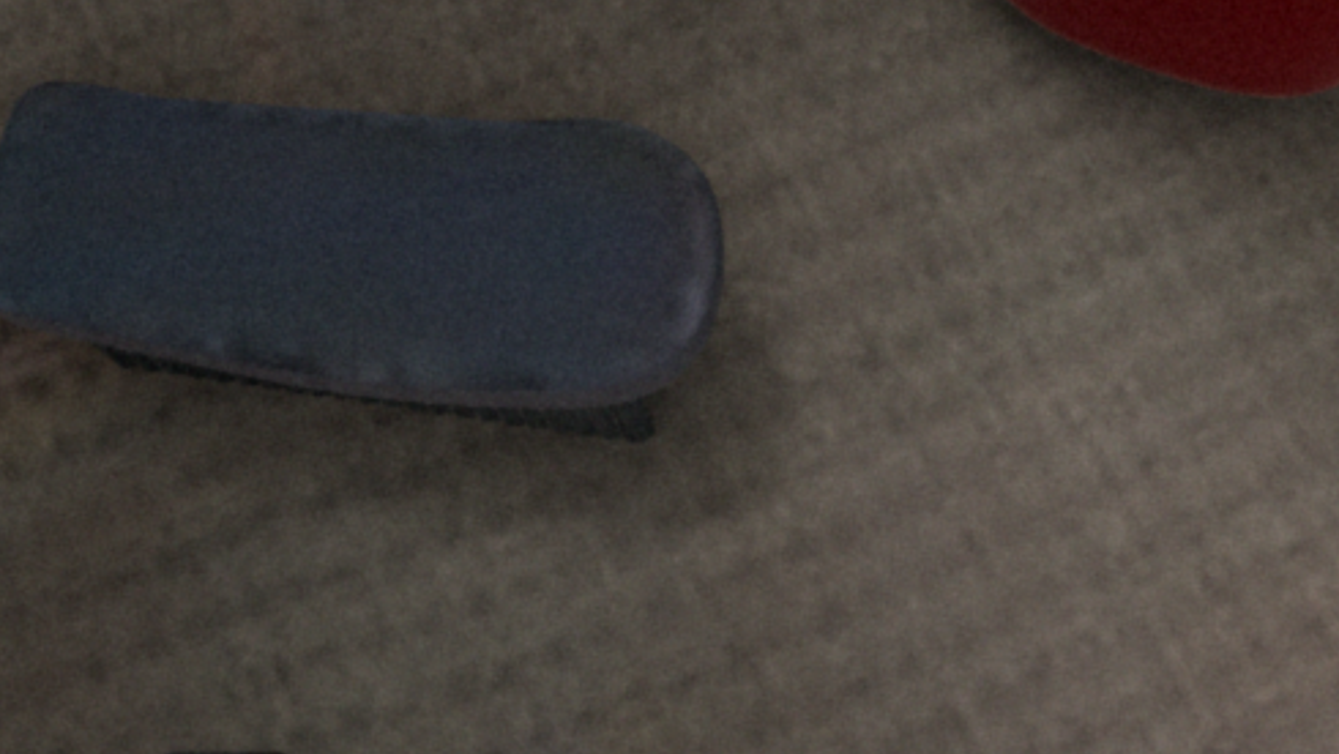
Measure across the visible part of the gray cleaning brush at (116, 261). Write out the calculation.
Real span: about 3.8 cm
Opposite edges: (105, 354), (137, 93)
Span in pixels = sqrt((137 - 105)^2 + (354 - 93)^2) = 263 px
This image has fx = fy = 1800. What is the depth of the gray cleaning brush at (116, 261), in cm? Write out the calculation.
Depth = focal length * real span / span in pixels = 1800 * 3.8 / 263 = 26.0 cm
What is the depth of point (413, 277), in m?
0.25
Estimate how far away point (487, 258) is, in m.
0.25
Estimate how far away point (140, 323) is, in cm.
25.1
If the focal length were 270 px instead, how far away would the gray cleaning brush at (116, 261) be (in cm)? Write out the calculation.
Depth = focal length * real span / span in pixels = 270 * 3.8 / 263 = 3.9 cm
